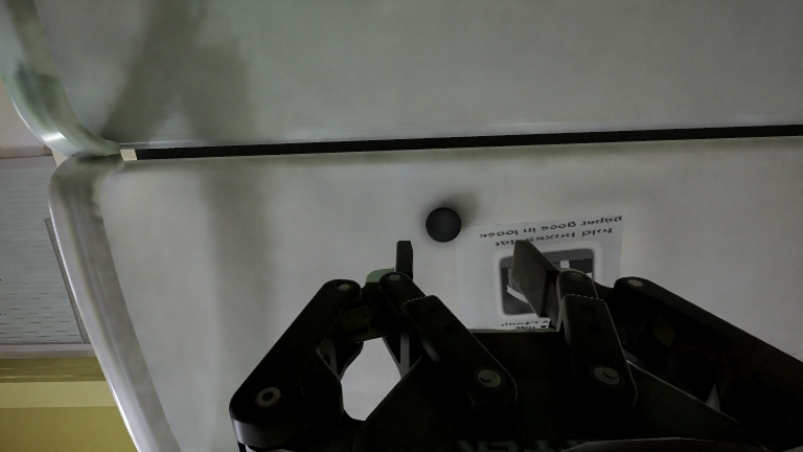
the spot at pixel (412,140) fingertip range	0.16 meters
the spot at pixel (637,185) side relative to gripper (left/right)	right
up-down alignment to the spot at pixel (476,304), tool frame	0.09 meters down
the spot at pixel (476,304) L-R distance from jaws	0.04 meters right
